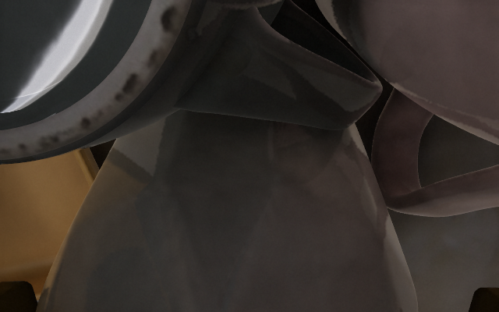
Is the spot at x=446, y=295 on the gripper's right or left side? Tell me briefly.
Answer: My answer: right.
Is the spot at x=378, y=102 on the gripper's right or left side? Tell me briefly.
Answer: My answer: right.
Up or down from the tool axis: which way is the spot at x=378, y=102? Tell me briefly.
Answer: The gripper should go up.
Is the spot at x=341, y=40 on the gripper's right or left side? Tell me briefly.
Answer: My answer: right.
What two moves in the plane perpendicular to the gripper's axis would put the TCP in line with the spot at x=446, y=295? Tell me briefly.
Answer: Move the gripper 8.2 cm right and 6.9 cm down.
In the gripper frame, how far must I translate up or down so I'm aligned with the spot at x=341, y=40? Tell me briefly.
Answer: Target offset 3.9 cm up.
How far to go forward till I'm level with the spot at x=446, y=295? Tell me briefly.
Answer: Still 7.4 cm.
